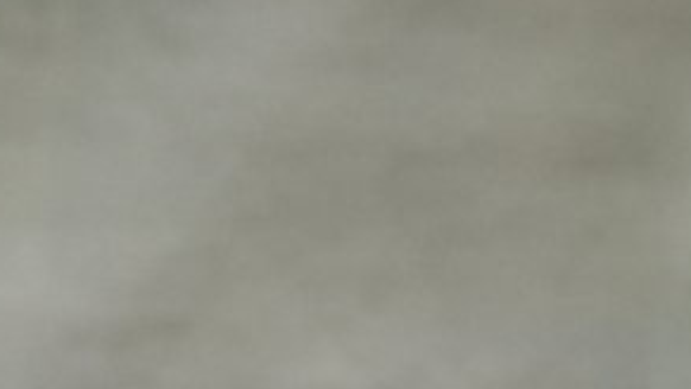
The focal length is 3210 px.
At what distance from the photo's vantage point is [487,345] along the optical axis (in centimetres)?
61.4

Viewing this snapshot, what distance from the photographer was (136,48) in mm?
524

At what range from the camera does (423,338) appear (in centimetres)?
59.9

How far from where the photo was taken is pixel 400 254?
58.8cm

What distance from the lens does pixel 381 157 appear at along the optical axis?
577 millimetres

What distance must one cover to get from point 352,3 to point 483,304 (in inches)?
3.04

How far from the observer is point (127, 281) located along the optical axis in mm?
536

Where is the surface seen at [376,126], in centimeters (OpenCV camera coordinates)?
(0.6, -1.2, 57.4)

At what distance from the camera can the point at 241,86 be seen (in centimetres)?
54.5

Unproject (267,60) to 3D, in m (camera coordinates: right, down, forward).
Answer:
(-0.013, -0.023, 0.548)

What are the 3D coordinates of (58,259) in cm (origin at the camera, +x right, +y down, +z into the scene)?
(-4.7, 1.1, 52.3)

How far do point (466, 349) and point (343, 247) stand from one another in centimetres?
4.6

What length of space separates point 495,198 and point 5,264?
0.123 meters

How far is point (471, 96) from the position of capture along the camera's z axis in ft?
1.943

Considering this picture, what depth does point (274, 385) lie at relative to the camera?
57.0cm

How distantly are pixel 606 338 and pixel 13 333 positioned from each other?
0.163 meters
